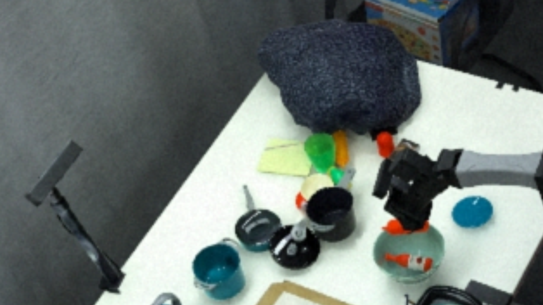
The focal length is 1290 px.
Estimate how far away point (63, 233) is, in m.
3.27
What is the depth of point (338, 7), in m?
4.38
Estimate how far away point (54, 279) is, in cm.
330.9
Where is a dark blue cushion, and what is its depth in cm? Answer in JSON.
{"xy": [372, 63], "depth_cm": 327.1}
